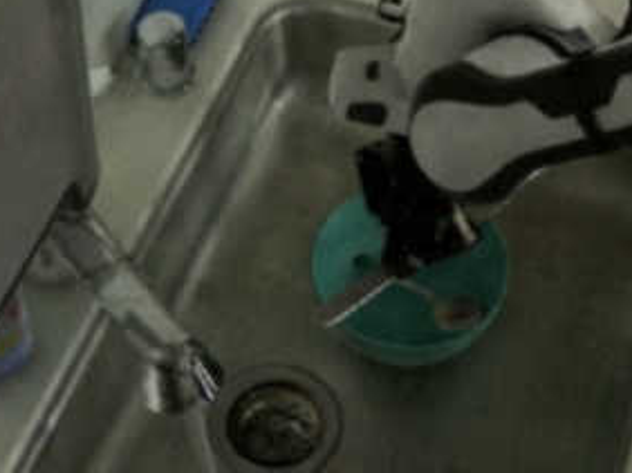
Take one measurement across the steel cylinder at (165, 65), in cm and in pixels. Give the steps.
True size ≈ 8.0 cm
Edge pixels: (165, 11), (165, 100)
Apparent size = 100 - 11 = 89 px
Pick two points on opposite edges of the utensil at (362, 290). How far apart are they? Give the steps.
True size ≈ 8.7 cm
Edge pixels: (312, 322), (396, 270)
Apparent size = sqrt((396 - 312)^2 + (322 - 270)^2) = 99 px
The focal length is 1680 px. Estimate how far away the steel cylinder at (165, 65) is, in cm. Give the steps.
Distance from the camera = focal length * true size / apparent size = 1680 * 8.0 / 89 = 151.0 cm
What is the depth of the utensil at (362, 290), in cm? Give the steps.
Distance from the camera = focal length * true size / apparent size = 1680 * 8.7 / 99 = 147.6 cm
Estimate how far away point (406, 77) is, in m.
1.253
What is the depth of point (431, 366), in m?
1.462
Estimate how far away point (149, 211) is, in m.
1.409
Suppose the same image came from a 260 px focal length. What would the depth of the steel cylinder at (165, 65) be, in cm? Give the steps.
Distance from the camera = focal length * true size / apparent size = 260 * 8.0 / 89 = 23.4 cm
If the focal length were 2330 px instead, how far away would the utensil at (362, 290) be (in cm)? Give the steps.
Distance from the camera = focal length * true size / apparent size = 2330 * 8.7 / 99 = 204.8 cm
